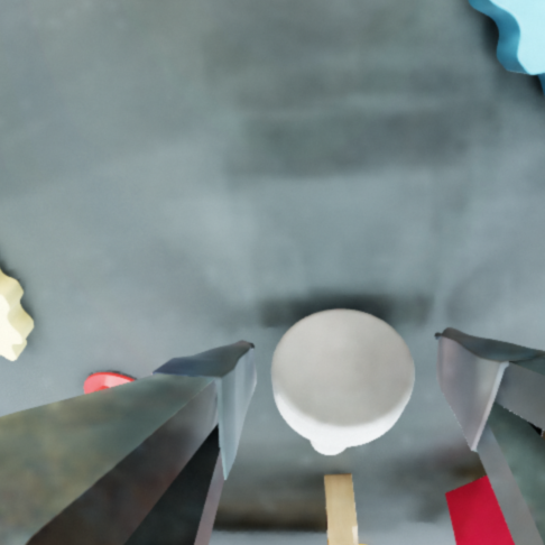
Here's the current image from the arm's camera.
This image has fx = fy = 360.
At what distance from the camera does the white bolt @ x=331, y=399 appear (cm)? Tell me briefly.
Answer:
About 7.2 centimeters from the camera.
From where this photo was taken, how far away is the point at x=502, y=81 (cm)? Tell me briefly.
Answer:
The point at x=502, y=81 sits about 5.7 centimeters away.
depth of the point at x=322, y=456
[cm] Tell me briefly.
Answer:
Depth: 14.1 centimeters.
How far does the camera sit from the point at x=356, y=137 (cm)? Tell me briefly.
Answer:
Somewhere near 6.8 centimeters.
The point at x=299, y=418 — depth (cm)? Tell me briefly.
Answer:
Looks like 7.0 centimeters.
